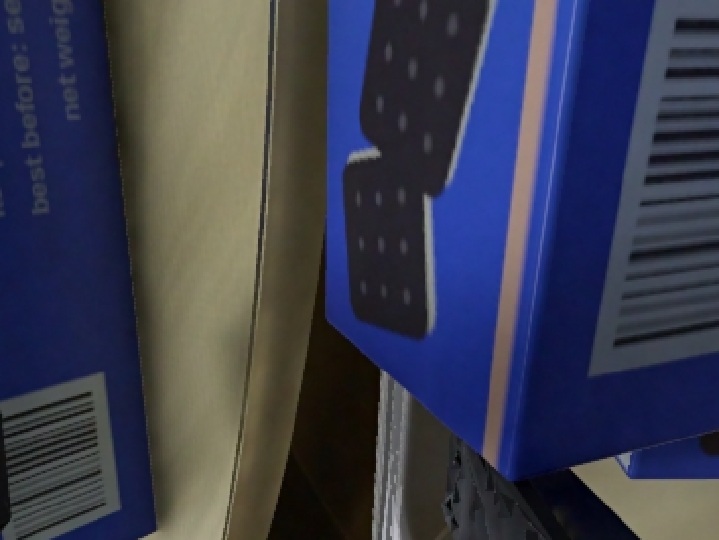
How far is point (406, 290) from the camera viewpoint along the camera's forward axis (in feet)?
0.31

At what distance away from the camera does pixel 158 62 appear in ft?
0.42

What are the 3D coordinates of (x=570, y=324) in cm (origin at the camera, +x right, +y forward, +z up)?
(2.2, 7.2, -0.6)

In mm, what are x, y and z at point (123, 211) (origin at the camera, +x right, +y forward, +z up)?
(-53, 149, 13)

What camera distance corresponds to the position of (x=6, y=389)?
13.8 cm

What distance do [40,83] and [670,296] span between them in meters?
0.12

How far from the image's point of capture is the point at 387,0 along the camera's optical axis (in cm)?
9.1

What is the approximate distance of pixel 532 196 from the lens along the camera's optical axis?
69mm

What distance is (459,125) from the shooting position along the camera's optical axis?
79mm

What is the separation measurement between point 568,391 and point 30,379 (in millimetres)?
116

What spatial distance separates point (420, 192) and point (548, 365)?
2.8cm

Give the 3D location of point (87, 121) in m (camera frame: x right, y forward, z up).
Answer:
(-0.056, 0.140, 0.030)

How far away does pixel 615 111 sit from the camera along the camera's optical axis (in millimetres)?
67

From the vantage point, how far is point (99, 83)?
0.14m

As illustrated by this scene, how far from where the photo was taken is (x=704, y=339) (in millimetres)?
82

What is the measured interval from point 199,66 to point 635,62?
77 mm
